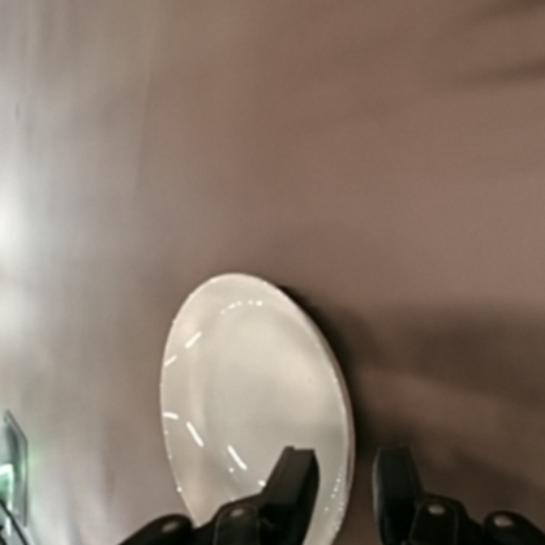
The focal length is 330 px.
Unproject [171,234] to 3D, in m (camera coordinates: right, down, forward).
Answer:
(-0.083, -0.033, 0.366)

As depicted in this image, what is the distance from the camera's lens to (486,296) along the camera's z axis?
135mm

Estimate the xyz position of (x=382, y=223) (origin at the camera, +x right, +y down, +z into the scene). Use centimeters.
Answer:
(6.7, -2.7, 18.2)

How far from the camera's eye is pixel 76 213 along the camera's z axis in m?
0.574

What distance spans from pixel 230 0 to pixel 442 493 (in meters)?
0.382

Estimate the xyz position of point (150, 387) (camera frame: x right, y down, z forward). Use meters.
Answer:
(-0.114, 0.126, 0.389)

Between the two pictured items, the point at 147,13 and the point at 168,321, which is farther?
the point at 147,13

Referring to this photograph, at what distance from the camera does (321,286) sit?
0.705 ft

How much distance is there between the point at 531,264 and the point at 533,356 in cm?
4.1

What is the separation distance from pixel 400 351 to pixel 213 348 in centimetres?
17.1

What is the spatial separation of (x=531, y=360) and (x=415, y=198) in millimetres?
98

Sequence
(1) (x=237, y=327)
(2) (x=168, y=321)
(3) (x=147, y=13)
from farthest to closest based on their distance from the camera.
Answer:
(3) (x=147, y=13) → (2) (x=168, y=321) → (1) (x=237, y=327)

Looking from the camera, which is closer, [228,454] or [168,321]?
[228,454]

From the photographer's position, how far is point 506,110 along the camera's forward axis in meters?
0.136

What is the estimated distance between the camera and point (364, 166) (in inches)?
7.67

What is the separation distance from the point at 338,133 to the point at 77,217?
0.465 m

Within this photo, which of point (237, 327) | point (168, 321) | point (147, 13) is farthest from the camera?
point (147, 13)

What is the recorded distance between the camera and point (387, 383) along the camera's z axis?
0.566 feet

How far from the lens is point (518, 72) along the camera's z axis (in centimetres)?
13.3

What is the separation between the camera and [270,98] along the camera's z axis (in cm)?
26.2

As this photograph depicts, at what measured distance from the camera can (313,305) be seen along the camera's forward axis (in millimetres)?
219

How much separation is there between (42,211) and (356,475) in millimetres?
697
